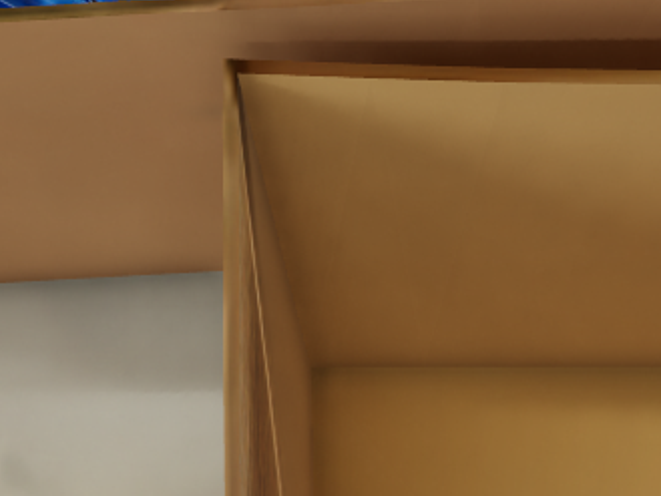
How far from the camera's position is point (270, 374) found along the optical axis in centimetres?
142.8

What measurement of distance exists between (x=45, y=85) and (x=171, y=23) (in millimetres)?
69

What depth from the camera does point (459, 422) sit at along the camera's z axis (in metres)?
1.570

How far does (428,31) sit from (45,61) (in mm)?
129

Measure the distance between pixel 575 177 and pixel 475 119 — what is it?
0.178 ft

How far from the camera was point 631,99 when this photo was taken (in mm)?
1374

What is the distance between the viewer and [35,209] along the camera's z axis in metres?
1.555

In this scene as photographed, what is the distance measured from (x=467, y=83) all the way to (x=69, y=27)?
5.23 inches

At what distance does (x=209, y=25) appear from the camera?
4.567 feet

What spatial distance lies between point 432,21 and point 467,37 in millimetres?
19

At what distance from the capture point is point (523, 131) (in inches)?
55.05

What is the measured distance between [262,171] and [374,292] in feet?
0.329

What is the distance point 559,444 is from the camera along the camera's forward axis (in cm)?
156.5

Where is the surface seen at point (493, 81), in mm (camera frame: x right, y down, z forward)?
(52, -54, 1367)

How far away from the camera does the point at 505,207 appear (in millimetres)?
1452

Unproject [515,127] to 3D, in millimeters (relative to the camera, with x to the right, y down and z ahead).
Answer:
(61, -40, 1396)

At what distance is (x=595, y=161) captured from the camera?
4.648 ft

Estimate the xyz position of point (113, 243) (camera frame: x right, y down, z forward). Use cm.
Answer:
(-8.1, -0.2, 159.3)
